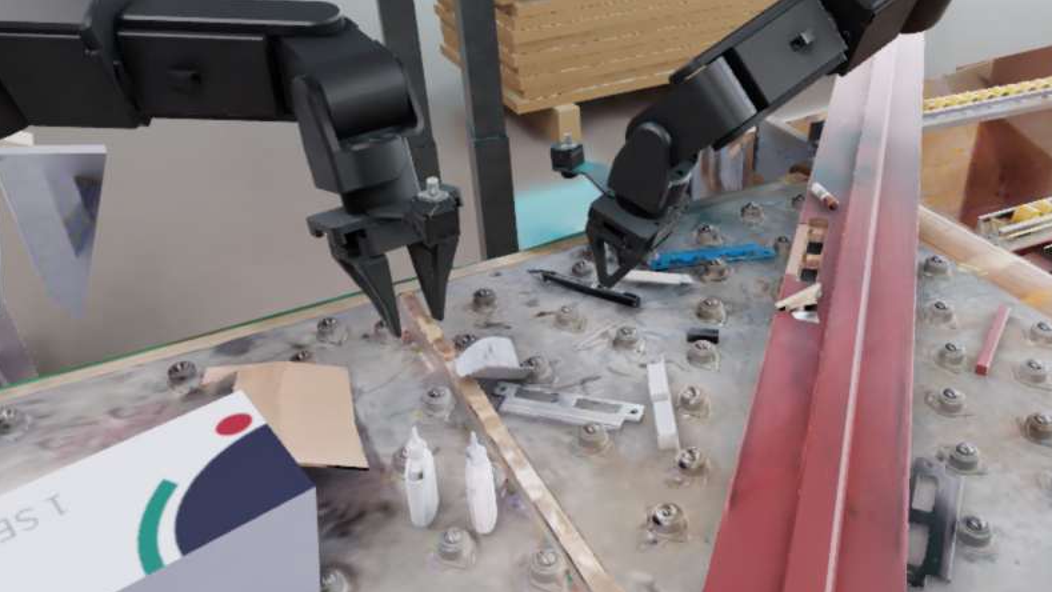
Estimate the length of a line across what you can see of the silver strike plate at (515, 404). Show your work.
Real size ≈ 14.1 cm
Opposite edges: (490, 395), (638, 420)
Apparent size = √((638 - 490)² + (420 - 395)²) = 150 px
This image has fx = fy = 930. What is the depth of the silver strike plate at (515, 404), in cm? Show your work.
Depth = focal length × real size / apparent size = 930 × 14.1 / 150 = 87.4 cm
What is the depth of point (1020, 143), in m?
2.095
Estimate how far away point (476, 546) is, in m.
0.717
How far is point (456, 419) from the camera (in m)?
0.844
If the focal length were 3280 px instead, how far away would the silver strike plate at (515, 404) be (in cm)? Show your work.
Depth = focal length × real size / apparent size = 3280 × 14.1 / 150 = 308.3 cm
